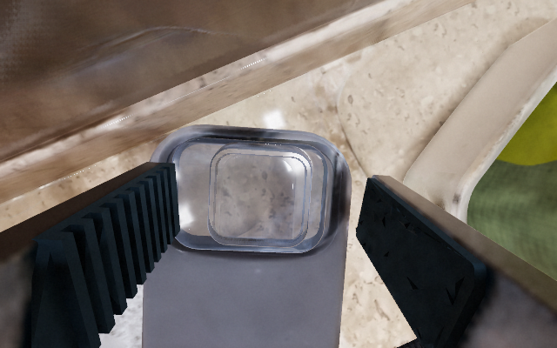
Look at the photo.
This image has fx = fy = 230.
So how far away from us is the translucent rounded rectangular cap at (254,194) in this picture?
approx. 8.5 cm
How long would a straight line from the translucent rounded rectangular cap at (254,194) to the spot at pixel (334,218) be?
approx. 4.3 cm
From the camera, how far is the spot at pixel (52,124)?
approx. 15.7 cm
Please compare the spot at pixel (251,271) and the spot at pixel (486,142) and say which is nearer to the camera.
the spot at pixel (251,271)
